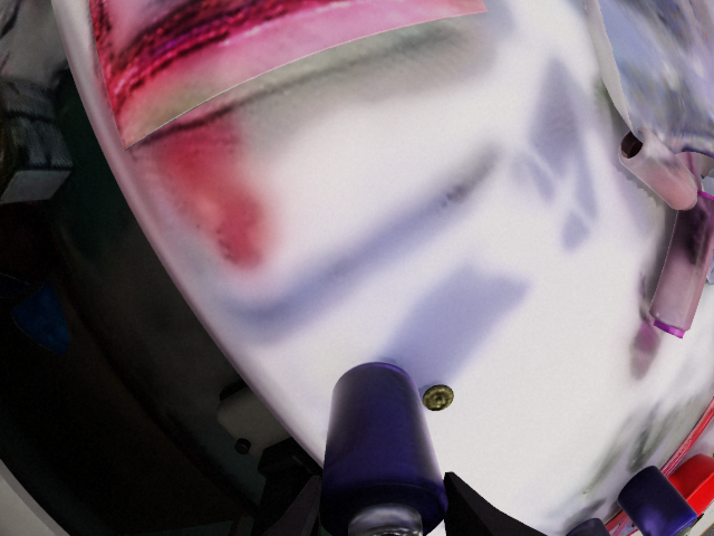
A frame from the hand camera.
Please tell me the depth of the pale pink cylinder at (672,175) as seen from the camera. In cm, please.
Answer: 12.8
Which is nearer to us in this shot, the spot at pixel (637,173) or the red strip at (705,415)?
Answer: spot at pixel (637,173)
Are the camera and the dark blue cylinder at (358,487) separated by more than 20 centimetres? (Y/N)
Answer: N
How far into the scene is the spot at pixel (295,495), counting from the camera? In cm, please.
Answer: 60.0
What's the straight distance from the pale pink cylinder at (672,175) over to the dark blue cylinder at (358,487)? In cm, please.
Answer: 22.3
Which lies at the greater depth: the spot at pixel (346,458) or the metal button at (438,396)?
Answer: metal button at (438,396)
